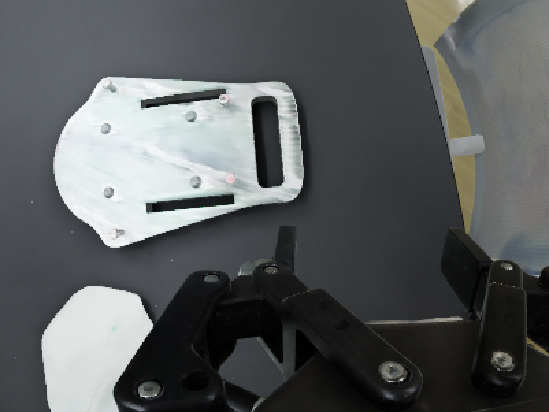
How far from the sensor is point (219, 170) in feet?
1.270

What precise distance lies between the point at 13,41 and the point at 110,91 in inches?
8.06

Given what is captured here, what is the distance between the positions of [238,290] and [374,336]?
0.163 ft

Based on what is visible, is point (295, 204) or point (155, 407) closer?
point (155, 407)

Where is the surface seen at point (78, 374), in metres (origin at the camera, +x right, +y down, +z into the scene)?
(-0.219, 0.184, 0.356)

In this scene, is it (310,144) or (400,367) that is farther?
(310,144)

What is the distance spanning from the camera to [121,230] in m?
0.378

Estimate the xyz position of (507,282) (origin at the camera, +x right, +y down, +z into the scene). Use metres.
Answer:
(0.073, 0.025, 0.102)

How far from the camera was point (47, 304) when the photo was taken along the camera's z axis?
406 mm

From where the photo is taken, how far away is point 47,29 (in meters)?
0.407

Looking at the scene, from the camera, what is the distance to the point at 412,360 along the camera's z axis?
7.9cm

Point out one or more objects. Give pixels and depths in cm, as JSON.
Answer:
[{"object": "whitish plate", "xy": [104, 178], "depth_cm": 38.6}]

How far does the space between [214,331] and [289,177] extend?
28.4 centimetres

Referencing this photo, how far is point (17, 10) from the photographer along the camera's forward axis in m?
0.407

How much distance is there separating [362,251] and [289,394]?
0.349 m

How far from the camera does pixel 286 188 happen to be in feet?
1.271

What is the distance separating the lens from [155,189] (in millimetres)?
386
